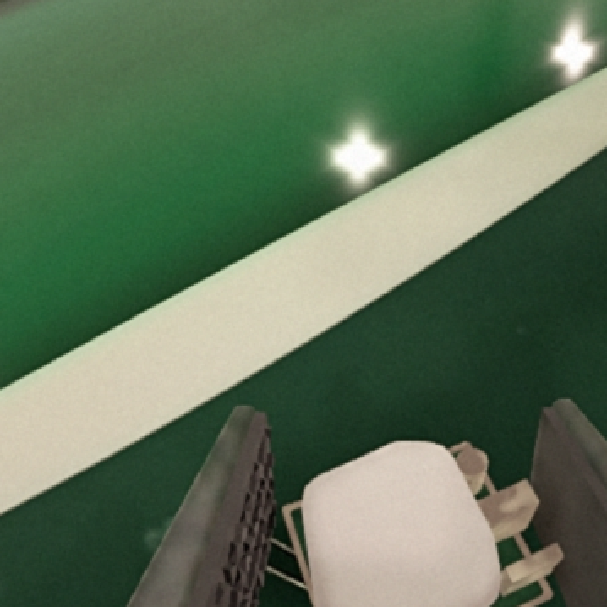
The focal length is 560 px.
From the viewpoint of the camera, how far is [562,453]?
0.085 metres

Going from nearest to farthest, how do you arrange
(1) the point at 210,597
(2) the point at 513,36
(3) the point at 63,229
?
(1) the point at 210,597, (3) the point at 63,229, (2) the point at 513,36

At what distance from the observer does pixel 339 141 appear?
9.20 inches

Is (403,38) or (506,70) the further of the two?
(403,38)

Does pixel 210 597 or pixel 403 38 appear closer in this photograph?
pixel 210 597

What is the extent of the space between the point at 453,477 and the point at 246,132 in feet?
0.635

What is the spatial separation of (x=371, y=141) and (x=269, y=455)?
16.7cm

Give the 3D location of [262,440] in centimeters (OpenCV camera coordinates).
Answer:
(-0.7, 2.4, 9.6)

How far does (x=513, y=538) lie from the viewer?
0.316ft

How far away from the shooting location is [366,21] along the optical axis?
0.298m

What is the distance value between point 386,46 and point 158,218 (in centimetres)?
16.1

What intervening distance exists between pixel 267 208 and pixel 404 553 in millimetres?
155

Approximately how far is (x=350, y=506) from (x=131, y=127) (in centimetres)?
22.2

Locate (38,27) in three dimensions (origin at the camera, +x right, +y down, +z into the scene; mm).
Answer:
(-199, -190, 339)

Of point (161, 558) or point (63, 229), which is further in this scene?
point (63, 229)

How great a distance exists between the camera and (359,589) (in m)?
0.079

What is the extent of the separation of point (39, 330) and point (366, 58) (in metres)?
0.208

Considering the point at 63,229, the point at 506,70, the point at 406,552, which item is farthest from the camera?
the point at 506,70

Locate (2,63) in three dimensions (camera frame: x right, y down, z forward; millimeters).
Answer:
(-207, -151, 313)

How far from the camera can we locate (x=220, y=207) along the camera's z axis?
0.216 meters

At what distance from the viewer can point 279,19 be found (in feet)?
1.005

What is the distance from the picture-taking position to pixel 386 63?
26.8cm

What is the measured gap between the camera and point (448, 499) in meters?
0.086
